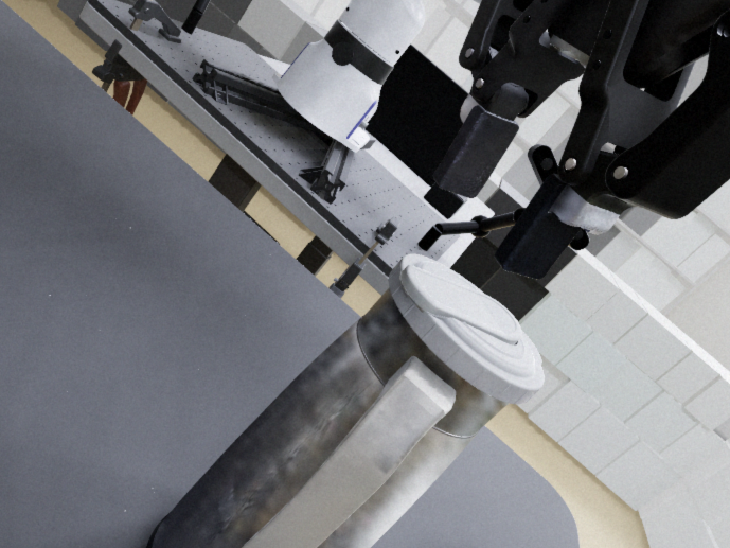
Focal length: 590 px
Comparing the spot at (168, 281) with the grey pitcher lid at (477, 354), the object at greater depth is the spot at (168, 281).
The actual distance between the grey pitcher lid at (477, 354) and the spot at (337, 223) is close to 0.590 metres.
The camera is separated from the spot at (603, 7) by 0.193 metres.
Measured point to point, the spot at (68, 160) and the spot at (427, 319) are 0.507 metres apart.
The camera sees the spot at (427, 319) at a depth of 0.241 metres.
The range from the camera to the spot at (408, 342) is 0.250 metres.
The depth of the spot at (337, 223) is 0.816 metres.
